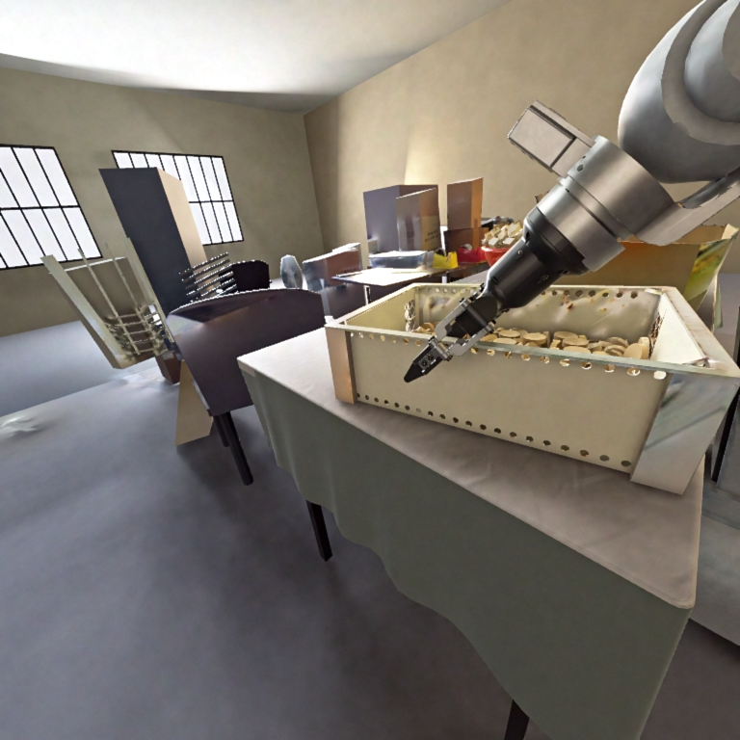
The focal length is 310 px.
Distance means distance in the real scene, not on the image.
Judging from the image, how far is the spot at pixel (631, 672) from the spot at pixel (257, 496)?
Roughly 136.5 centimetres.

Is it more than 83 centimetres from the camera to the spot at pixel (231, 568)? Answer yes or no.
yes

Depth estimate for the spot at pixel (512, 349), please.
Looks like 33.8 centimetres.

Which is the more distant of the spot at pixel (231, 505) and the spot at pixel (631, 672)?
the spot at pixel (231, 505)

